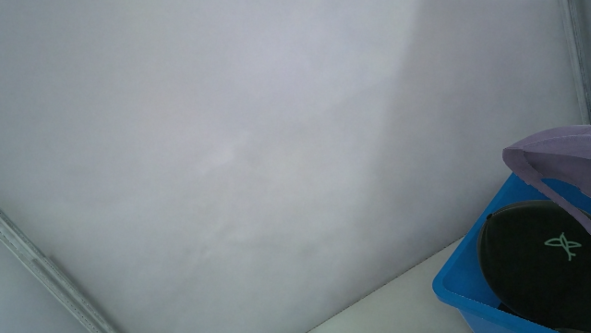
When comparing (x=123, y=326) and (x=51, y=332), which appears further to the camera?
(x=123, y=326)

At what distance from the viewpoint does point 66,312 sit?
2.097 ft

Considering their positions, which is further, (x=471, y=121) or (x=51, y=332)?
(x=471, y=121)

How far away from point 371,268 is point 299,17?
58.9 cm

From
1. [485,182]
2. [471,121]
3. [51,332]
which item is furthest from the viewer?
[485,182]

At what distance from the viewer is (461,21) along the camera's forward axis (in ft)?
2.33

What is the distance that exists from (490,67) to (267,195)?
57.3 centimetres

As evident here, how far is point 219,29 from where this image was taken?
60.6cm

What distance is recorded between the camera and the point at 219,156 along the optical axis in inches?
26.20

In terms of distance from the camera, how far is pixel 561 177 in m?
0.36

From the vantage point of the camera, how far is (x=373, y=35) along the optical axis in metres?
0.67

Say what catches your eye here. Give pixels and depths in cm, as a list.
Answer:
- purple hat [538, 159]: 36.1 cm

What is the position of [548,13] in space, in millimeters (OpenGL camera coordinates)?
(566, 341, -751)

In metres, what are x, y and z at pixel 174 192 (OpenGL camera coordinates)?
(-0.239, -0.052, -0.663)

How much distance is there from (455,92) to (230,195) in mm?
542

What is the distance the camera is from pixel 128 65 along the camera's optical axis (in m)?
0.59

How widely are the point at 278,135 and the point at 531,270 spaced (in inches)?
18.73

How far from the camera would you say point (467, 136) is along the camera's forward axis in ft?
2.58
